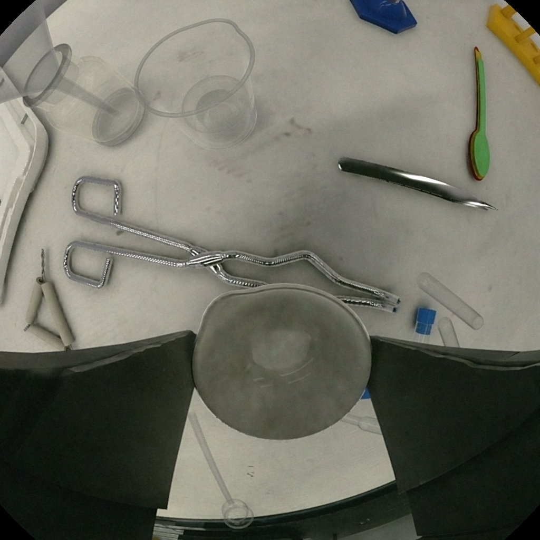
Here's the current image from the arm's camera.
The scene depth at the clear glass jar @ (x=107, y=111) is 0.09 m.
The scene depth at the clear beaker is 0.08 m.
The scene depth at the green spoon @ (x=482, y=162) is 0.12 m.
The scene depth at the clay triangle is 0.14 m.
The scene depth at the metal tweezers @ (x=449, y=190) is 0.12 m.
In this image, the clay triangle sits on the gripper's left.
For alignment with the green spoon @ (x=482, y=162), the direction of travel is right.
